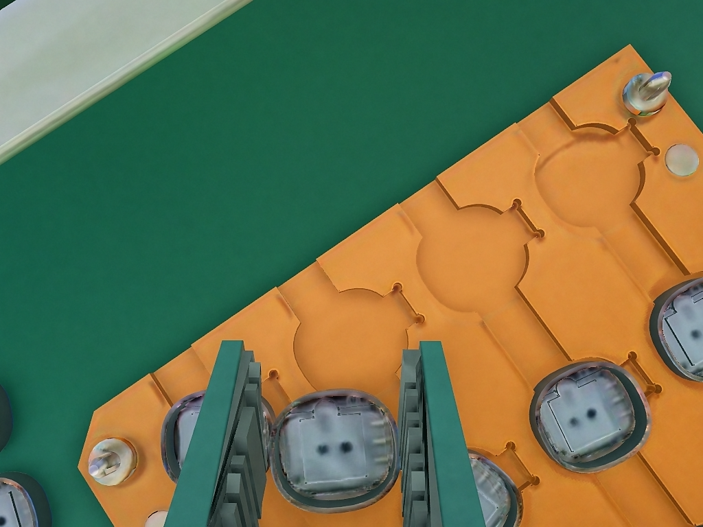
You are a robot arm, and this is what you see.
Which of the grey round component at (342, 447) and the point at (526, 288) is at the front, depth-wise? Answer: Between the grey round component at (342, 447) and the point at (526, 288), the lens is nearest to the grey round component at (342, 447).
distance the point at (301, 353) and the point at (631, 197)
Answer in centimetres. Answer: The point at (631, 197) lies at a distance from the point at (301, 353) of about 10.1 centimetres.
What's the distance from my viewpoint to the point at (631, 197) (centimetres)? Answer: From the viewpoint of this photo, the point at (631, 197) is 16.8 centimetres away.
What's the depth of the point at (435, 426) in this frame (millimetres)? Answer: The camera sees the point at (435, 426) at a depth of 100 millimetres.
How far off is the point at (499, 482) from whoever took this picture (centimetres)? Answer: The camera sees the point at (499, 482) at a depth of 15.5 centimetres.
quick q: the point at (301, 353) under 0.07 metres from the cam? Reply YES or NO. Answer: NO
